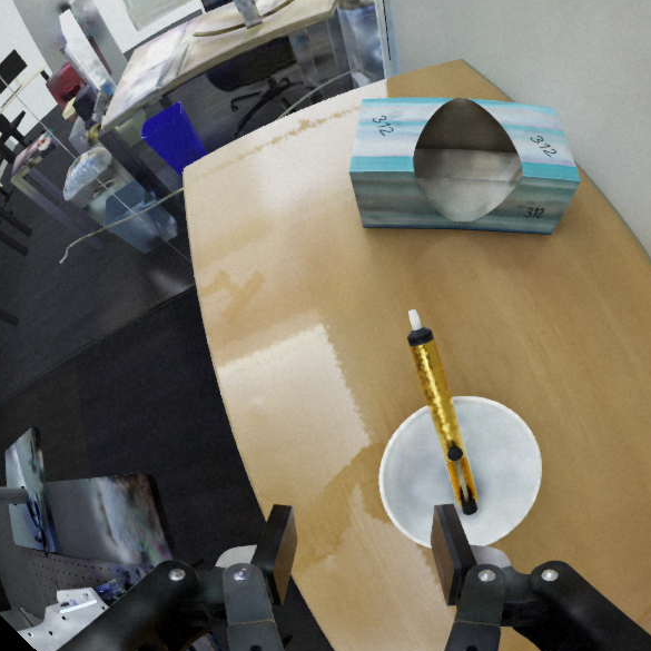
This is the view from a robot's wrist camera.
To bring the fingertips to the striped cardboard box seen at (x=528, y=137), the gripper must move 16.8 centimeters to the right, 24.8 centimeters up and 18.0 centimeters forward.
To bring the fingertips to the gold desoldering pump, the gripper must move 5.3 centimeters to the right, 0.7 centimeters up and 11.2 centimeters forward.
To bring the fingertips to point (x=314, y=265), the gripper must move 5.7 centimeters to the left, 12.0 centimeters up and 27.0 centimeters forward.
To bring the fingertips to point (x=532, y=248), the gripper must move 19.3 centimeters to the right, 13.9 centimeters up and 23.9 centimeters forward.
To line up with point (x=351, y=436), the gripper must shift left.
Measured from the camera, point (x=351, y=436) is 30.6 centimeters away.
